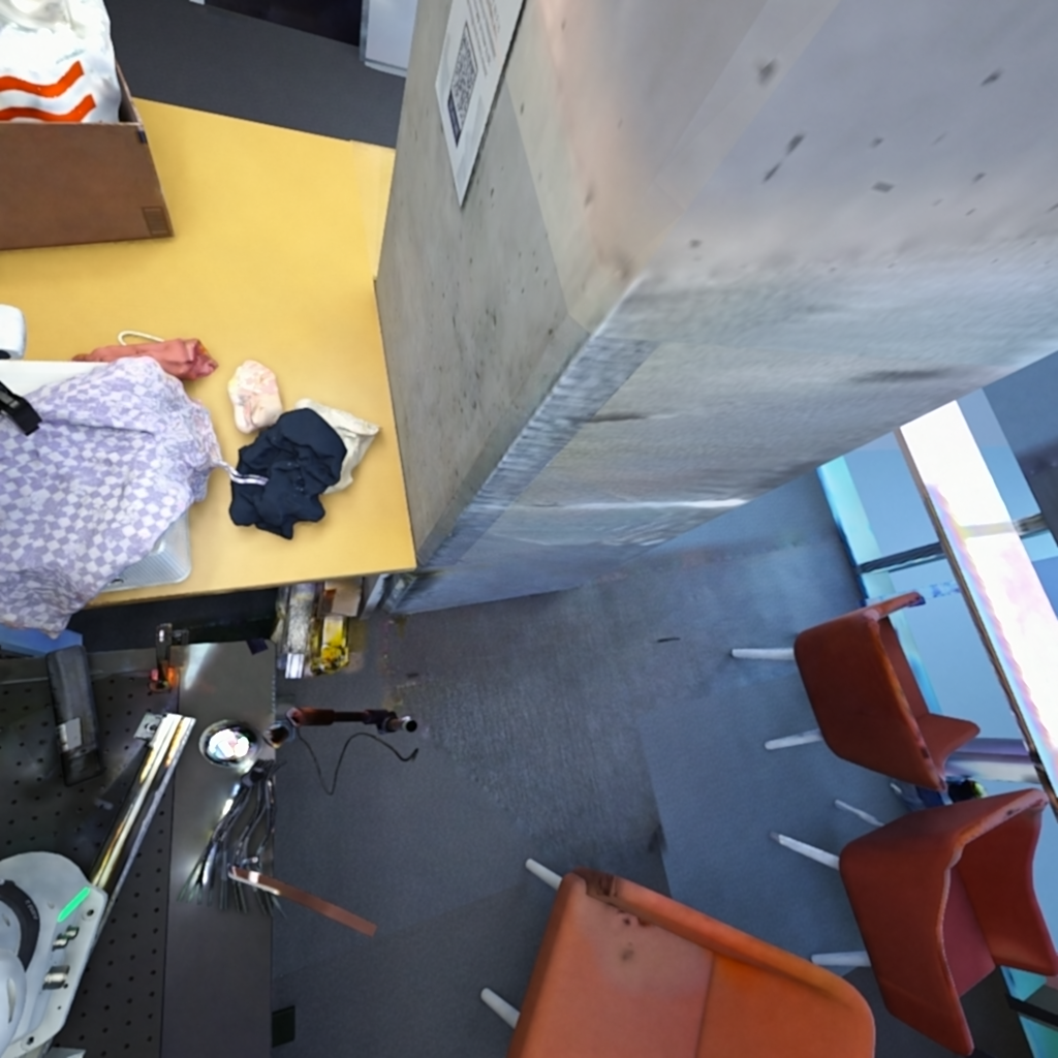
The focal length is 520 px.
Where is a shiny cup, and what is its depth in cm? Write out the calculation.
Position in the image: (227, 735)
Edges: (231, 720), (231, 767)
Span in pixels = 767 - 720 = 47 px
Actual span ~ 7.2 cm
Distance from the camera = focal length * actual span / span in pixels = 520 * 7.2 / 47 = 79.7 cm
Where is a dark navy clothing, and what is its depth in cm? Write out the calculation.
Position in the image: (313, 450)
Edges: (271, 533), (304, 407)
Span in pixels = sqrt((304 - 271)**2 + (533 - 407)**2) = 130 px
Actual span ~ 26.8 cm
Distance from the camera = focal length * actual span / span in pixels = 520 * 26.8 / 130 = 107.2 cm
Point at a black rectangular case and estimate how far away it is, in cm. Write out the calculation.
Position in the image: (76, 695)
Edges: (64, 647), (85, 781)
Span in pixels = sqrt((85 - 64)**2 + (781 - 647)**2) = 136 px
Actual span ~ 19.8 cm
Distance from the camera = focal length * actual span / span in pixels = 520 * 19.8 / 136 = 75.7 cm
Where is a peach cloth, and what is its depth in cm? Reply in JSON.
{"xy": [254, 395], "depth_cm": 110.3}
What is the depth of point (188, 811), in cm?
81.6
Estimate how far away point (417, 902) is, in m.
1.60
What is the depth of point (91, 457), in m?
0.86
